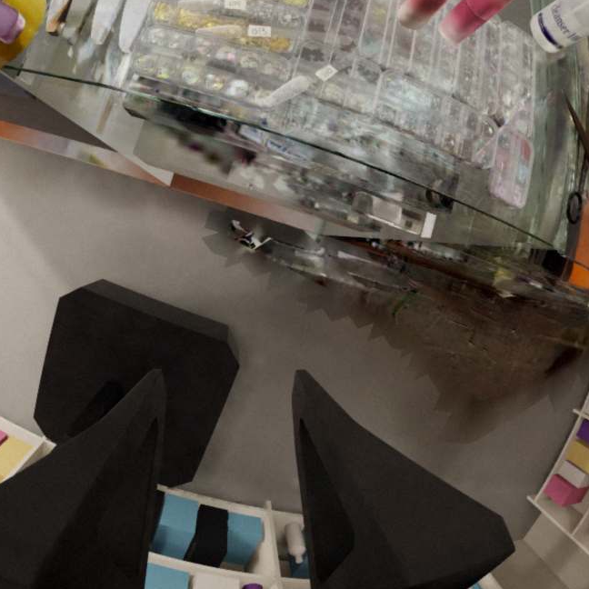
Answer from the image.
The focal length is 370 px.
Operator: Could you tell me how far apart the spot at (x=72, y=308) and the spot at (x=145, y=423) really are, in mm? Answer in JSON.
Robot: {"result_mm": 1129}
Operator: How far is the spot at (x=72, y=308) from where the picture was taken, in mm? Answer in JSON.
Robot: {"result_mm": 1013}
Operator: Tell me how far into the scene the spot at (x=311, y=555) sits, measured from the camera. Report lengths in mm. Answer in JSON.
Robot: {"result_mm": 86}
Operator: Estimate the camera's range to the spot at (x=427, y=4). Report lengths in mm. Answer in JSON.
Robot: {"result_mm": 201}
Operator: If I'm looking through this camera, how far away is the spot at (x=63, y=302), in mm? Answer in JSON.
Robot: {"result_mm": 1004}
